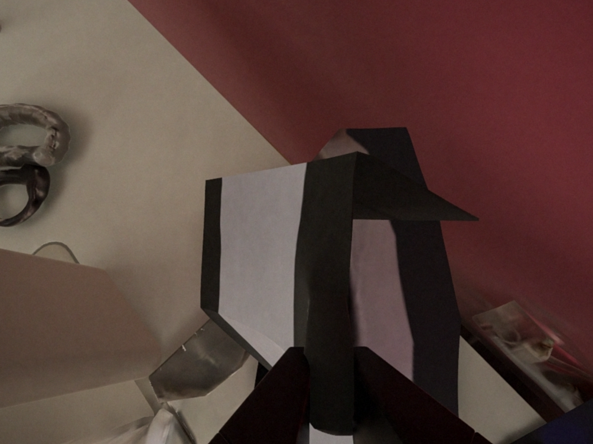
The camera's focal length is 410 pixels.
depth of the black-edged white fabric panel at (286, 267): 4.6 in.
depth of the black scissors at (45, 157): 10.9 in.
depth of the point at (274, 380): 2.8 in.
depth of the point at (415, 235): 7.9 in.
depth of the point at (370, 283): 7.8 in.
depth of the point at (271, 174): 5.1 in.
